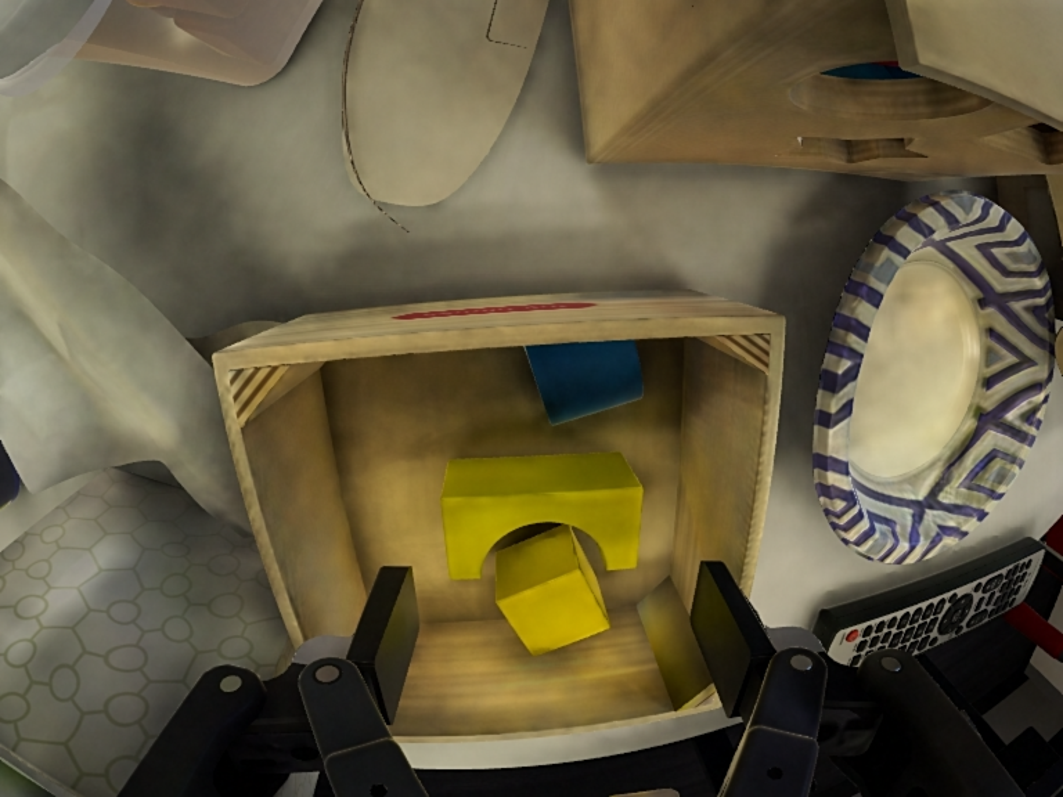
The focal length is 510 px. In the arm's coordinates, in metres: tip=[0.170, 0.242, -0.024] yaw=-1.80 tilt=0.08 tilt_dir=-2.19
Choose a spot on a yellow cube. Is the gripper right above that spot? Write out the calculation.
Yellow cube: at (546, 597)
Going straight down, the gripper lands at: (540, 497)
Offset right in the picture ≈ 0.000 m
Offset up in the picture ≈ -0.021 m
Picture right, in the arm's axes = (cos(yaw), sin(yaw)) = (cos(-1.80), sin(-1.80)) = (-0.227, -0.974)
Picture up, in the arm's axes = (-sin(yaw), cos(yaw)) = (0.974, -0.227)
Move = offset right × picture right + offset up × picture up = 0.000 × (-0.227, -0.974) + (-0.021) × (0.974, -0.227) = (-0.020, 0.005) m
New position = tip + move = (0.170, 0.242) + (-0.020, 0.005) = (0.150, 0.247) m
Distance to move = √((-0.020)² + 0.005²) = 0.021 m
Lined up (within 0.02 m)? 0.021 ≥ 0.02, so no
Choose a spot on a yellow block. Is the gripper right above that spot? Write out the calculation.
Yellow block: at (559, 487)
Going straight down, the gripper lands at: (540, 497)
Offset right in the picture ≈ 0.003 m
Offset up in the picture ≈ 0.017 m
Picture right, in the arm's axes = (cos(yaw), sin(yaw)) = (cos(-1.80), sin(-1.80)) = (-0.227, -0.974)
Picture up, in the arm's axes = (-sin(yaw), cos(yaw)) = (0.974, -0.227)
Move = offset right × picture right + offset up × picture up = 0.003 × (-0.227, -0.974) + 0.017 × (0.974, -0.227) = (0.016, -0.007) m
New position = tip + move = (0.170, 0.242) + (0.016, -0.007) = (0.186, 0.235) m
Distance to move = √(0.016² + (-0.007)²) = 0.017 m
Lined up (within 0.02 m)? 0.017 < 0.02, so yes
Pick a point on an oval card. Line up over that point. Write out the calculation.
Oval card: at (446, 90)
Going straight down, the gripper lands at: (540, 497)
Offset right in the picture ≈ -0.029 m
Offset up in the picture ≈ 0.138 m
Picture right, in the arm's axes = (cos(yaw), sin(yaw)) = (cos(-1.80), sin(-1.80)) = (-0.227, -0.974)
Picture up, in the arm's axes = (-sin(yaw), cos(yaw)) = (0.974, -0.227)
Move = offset right × picture right + offset up × picture up = -0.029 × (-0.227, -0.974) + 0.138 × (0.974, -0.227) = (0.141, -0.003) m
New position = tip + move = (0.170, 0.242) + (0.141, -0.003) = (0.311, 0.239) m
Distance to move = √(0.141² + (-0.003)²) = 0.141 m
Lined up already (within 0.02 m)? 0.141 ≥ 0.02, so no
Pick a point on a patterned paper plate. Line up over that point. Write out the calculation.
Patterned paper plate: at (977, 280)
Going straight down, the gripper lands at: (540, 497)
Offset right in the picture ≈ 0.192 m
Offset up in the picture ≈ 0.088 m
Picture right, in the arm's axes = (cos(yaw), sin(yaw)) = (cos(-1.80), sin(-1.80)) = (-0.227, -0.974)
Picture up, in the arm's axes = (-sin(yaw), cos(yaw)) = (0.974, -0.227)
Move = offset right × picture right + offset up × picture up = 0.192 × (-0.227, -0.974) + 0.088 × (0.974, -0.227) = (0.042, -0.207) m
New position = tip + move = (0.170, 0.242) + (0.042, -0.207) = (0.212, 0.035) m
Distance to move = √(0.042² + (-0.207)²) = 0.211 m
Lined up already (within 0.02 m)? 0.211 ≥ 0.02, so no
